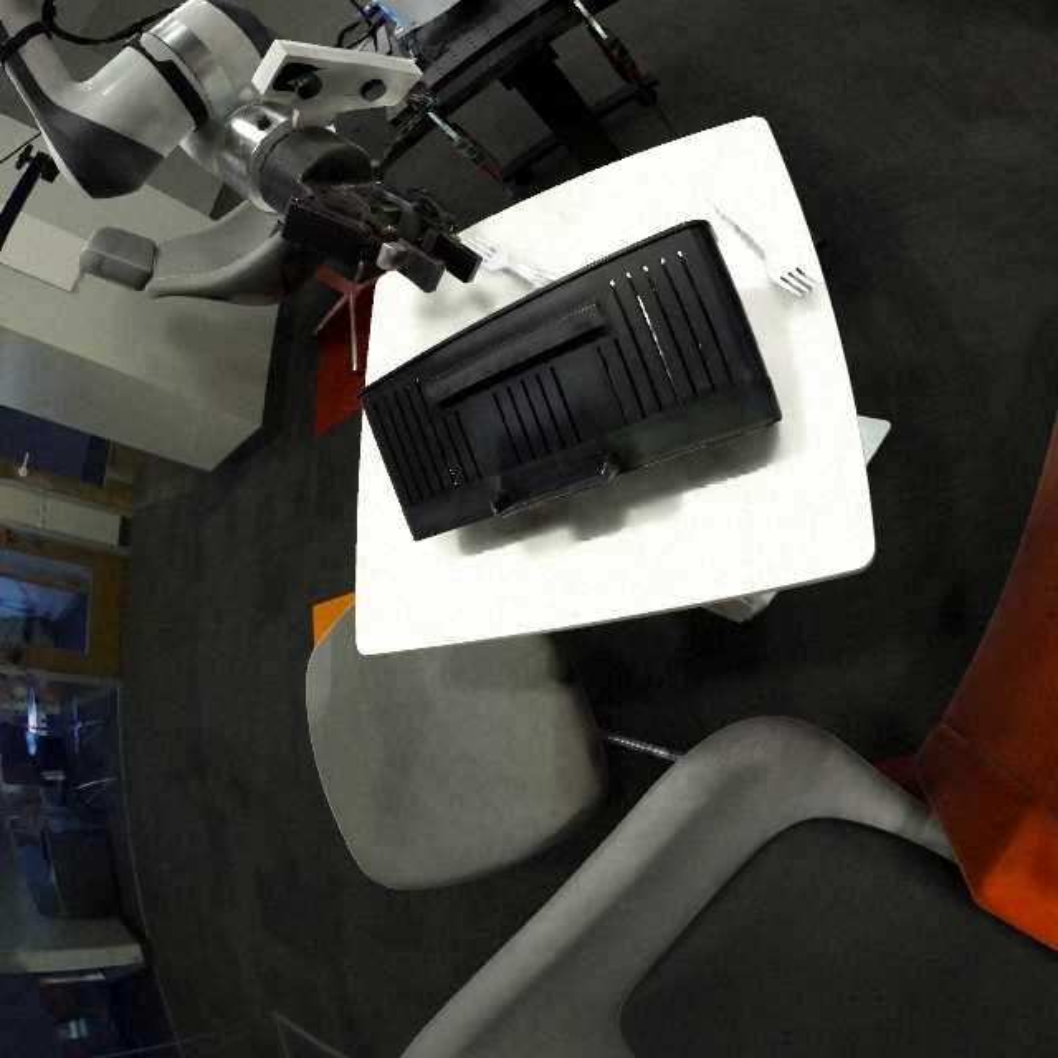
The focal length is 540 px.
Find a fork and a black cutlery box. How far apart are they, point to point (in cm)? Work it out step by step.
Fork: pixel (777, 265), depth ≈ 30.9 cm
Black cutlery box: pixel (567, 354), depth ≈ 28.6 cm
Offset in the image plane ≈ 16.7 cm
Depth offset = 30.9 - 28.6 = 2.3 cm
Straight-line distance = √(offset in the image plane² + depth offset²) = √(16.7² + 2.3²) = 16.9 cm
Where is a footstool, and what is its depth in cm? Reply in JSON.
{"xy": [410, 795], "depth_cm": 71.4}
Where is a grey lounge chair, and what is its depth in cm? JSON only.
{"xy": [200, 266], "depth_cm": 135.3}
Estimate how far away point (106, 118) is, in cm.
20.7
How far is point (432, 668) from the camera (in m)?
0.751
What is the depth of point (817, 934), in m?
0.372
